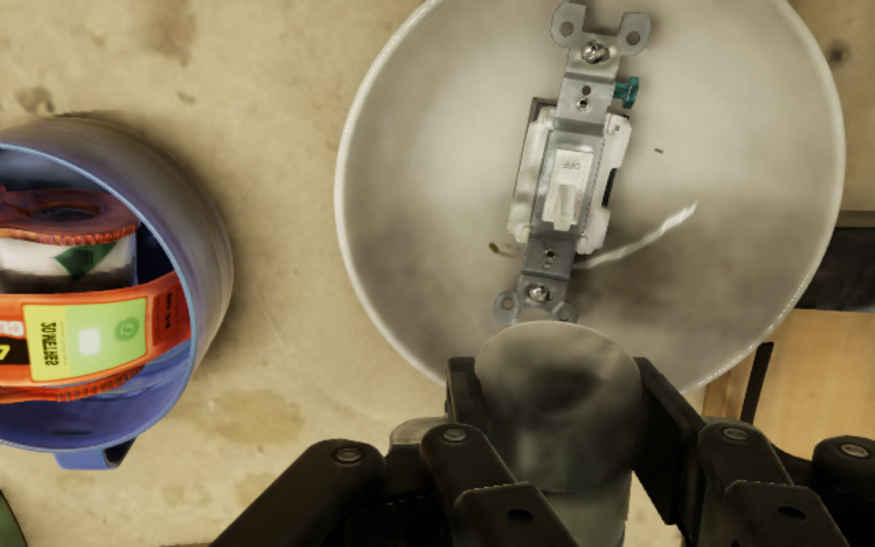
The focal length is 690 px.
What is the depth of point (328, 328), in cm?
26.8
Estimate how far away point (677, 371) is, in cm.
22.2
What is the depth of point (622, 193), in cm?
23.8
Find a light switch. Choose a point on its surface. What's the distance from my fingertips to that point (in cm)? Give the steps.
Where the fingertips would meet: pixel (543, 392), depth ≈ 16.8 cm
Light switch: pixel (574, 179), depth ≈ 21.3 cm
Forward = object depth - fingertip depth = 21.3 - 16.8 = 4.5 cm
Right of the fingertips ≈ 1.7 cm
Down from the fingertips ≈ -5.8 cm
Distance = sqrt(forward^2 + right^2 + down^2) = sqrt(4.5^2 + 1.7^2 + (-5.8)^2) = 7.5 cm
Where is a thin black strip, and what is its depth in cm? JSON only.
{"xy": [760, 350], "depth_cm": 21.2}
